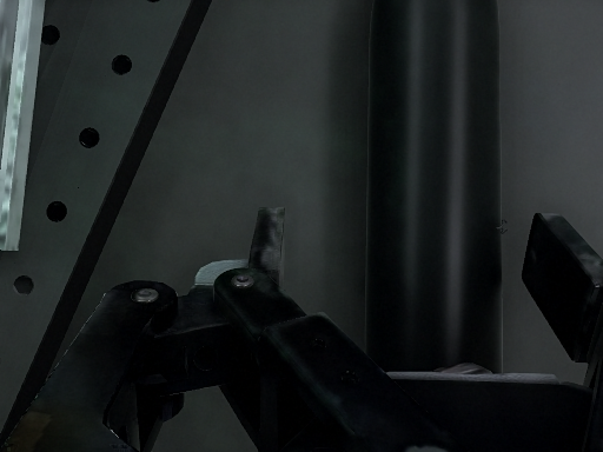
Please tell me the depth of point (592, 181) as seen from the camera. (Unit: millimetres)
198 mm.
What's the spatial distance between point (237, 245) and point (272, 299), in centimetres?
8.7 cm.
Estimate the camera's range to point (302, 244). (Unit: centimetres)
20.0 cm.
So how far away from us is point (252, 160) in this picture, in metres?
0.203 m.
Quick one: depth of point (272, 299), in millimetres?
116 mm.
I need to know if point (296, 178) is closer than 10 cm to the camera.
No.
